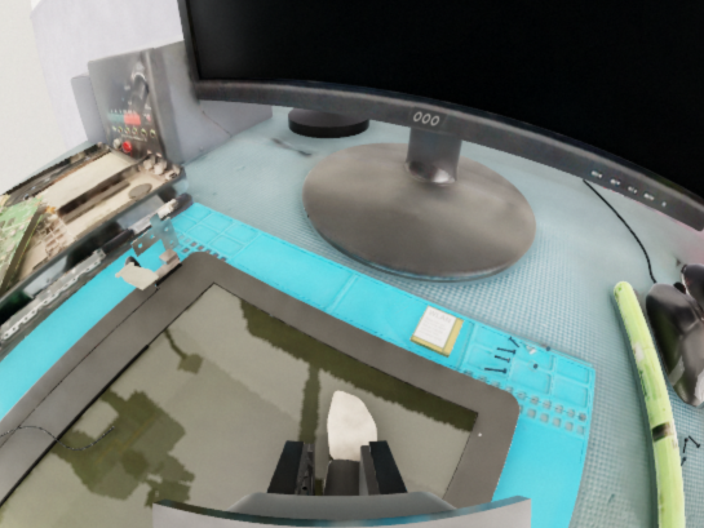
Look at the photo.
Operator: Which sits further from the lens, the black screen panel @ (x=479, y=473) or the black mouse @ (x=686, y=367)?
Robot: The black mouse.
Operator: Which is the far one, pixel (x=469, y=103) or pixel (x=519, y=8)?
Robot: Pixel (x=469, y=103).
Operator: Seen from the camera, which is farther off, pixel (x=141, y=222) or the bright green tube @ (x=664, y=424)?
Robot: Pixel (x=141, y=222).
Operator: What's the camera's distance to pixel (x=330, y=318)?
Robot: 0.195 meters.
Operator: Tell me the distance from the camera to pixel (x=261, y=456).
Robot: 0.136 meters.
Operator: How far off is pixel (x=319, y=189) from whoever took this picture?
Robot: 0.298 meters.
Operator: how far between the bright green tube @ (x=664, y=424) and the black mouse @ (x=686, y=367)
Robot: 0.062 meters.
